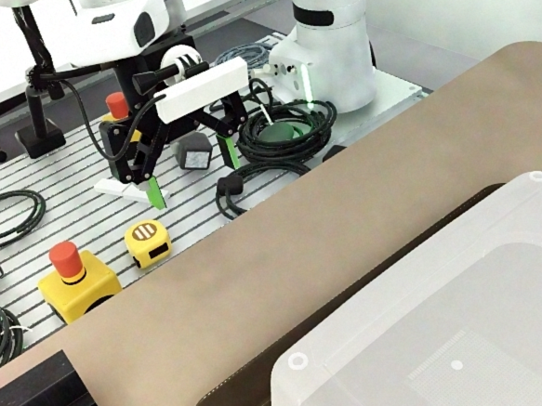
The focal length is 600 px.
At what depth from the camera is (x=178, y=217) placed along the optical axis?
891 mm

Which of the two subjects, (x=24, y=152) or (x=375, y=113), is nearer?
(x=375, y=113)

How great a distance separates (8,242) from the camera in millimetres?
885

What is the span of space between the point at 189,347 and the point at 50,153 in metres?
0.656

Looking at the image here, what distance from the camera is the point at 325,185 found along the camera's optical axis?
0.694 m

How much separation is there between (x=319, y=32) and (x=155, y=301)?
52.6cm

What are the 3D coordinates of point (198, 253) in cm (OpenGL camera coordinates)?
(-7.7, -5.3, -63.7)

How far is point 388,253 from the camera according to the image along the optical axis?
599 mm

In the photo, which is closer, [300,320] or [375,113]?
[300,320]

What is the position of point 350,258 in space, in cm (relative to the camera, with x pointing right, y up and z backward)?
(7.9, -5.5, -60.0)

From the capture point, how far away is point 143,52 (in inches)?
20.33

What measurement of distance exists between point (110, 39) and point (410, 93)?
0.689 meters

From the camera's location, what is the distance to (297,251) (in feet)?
2.029

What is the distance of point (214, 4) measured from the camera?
1.314 meters

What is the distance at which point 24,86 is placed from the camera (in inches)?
44.61

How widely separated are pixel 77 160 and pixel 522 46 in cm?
73.2

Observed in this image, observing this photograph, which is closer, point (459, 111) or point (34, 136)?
point (459, 111)
